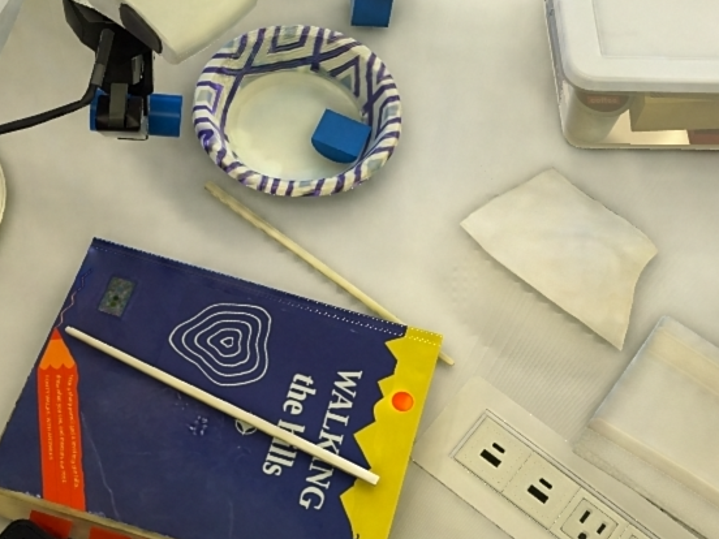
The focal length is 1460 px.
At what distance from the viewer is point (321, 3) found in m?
1.14

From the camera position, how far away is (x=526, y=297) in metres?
1.03

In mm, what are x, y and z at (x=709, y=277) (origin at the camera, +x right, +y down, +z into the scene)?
(253, 6, 1052)

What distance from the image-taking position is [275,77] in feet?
3.59

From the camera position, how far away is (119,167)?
105.0cm

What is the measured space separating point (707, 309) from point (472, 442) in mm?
206

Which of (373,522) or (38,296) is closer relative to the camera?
(373,522)

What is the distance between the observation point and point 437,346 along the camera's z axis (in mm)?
956

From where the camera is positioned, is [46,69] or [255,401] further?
[46,69]

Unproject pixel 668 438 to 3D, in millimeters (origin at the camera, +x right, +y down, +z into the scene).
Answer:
(206, 112, 974)

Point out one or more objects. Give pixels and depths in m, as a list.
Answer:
- white rectangular slab (649, 439): 0.972 m
- blue book (91, 477): 0.888 m
- patterned bowl (267, 89): 1.092 m

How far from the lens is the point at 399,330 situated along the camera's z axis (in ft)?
3.15

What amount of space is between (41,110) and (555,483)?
455mm

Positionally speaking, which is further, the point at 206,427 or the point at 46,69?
the point at 46,69

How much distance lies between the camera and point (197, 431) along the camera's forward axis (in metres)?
0.91

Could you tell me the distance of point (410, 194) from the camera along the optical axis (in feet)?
3.48

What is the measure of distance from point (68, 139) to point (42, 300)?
13.1 centimetres

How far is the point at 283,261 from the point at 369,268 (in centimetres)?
6.0
